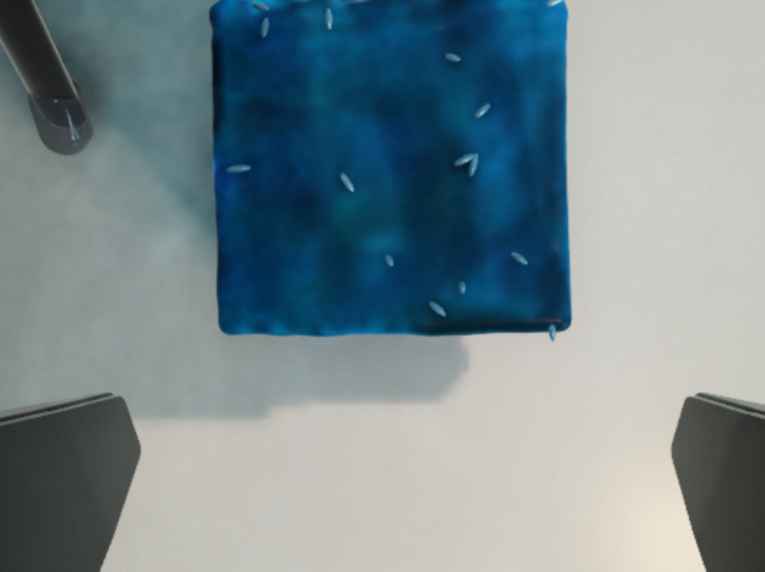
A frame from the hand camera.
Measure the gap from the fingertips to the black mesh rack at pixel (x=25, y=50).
0.114 metres

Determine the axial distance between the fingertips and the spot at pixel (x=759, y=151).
0.097 metres

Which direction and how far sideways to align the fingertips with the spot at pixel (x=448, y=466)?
0.008 metres to the right

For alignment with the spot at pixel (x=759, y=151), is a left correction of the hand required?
no

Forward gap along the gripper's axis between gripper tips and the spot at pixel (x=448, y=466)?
0.049 metres

